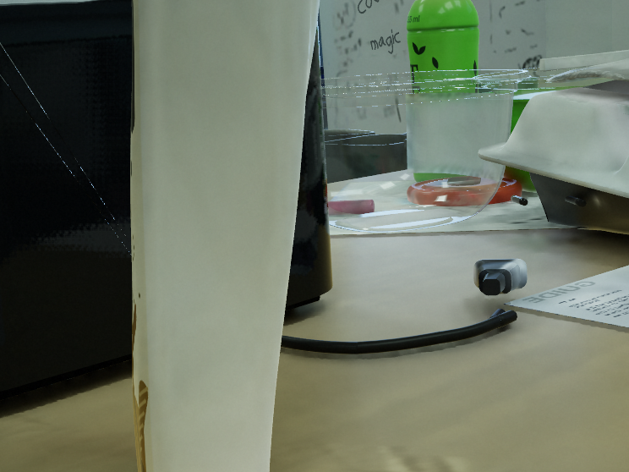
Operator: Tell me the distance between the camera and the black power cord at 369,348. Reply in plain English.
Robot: It's roughly 49.1 cm from the lens.
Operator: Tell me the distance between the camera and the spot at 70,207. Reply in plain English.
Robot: It's roughly 44.9 cm from the lens.
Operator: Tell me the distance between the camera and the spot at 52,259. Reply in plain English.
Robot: It's roughly 44.5 cm from the lens.
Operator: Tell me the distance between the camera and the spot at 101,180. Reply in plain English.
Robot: It's roughly 45.9 cm from the lens.
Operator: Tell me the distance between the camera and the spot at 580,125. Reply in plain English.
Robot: It's roughly 69.2 cm from the lens.
